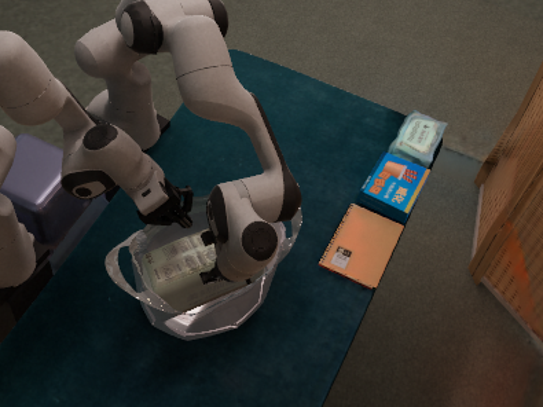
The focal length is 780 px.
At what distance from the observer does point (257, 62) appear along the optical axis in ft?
7.687

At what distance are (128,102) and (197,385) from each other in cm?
71.6

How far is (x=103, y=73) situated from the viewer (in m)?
1.804

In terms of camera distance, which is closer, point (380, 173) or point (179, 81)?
point (179, 81)

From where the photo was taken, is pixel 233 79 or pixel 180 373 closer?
pixel 233 79

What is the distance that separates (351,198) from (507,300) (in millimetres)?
939

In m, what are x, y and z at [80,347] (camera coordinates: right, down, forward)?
(-0.431, 0.324, 1.766)

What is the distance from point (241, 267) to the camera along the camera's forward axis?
1.446 metres

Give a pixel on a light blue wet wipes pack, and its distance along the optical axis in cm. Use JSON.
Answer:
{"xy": [413, 138], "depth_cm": 214.8}

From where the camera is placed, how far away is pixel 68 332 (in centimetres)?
178.5

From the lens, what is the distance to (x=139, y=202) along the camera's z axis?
5.283 ft

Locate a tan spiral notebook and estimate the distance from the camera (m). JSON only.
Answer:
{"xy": [353, 249], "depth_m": 1.968}

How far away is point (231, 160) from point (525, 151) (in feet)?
3.298

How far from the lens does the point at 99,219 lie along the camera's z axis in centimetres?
196.9

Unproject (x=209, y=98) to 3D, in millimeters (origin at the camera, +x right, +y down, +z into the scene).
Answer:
(-115, -195, 1443)

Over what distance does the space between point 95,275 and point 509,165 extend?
151.3 centimetres

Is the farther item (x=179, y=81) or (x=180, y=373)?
(x=180, y=373)

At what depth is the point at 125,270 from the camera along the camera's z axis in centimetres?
189.1

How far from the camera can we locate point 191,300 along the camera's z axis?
1806mm

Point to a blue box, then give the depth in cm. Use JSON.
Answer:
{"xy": [395, 200], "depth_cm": 202.7}
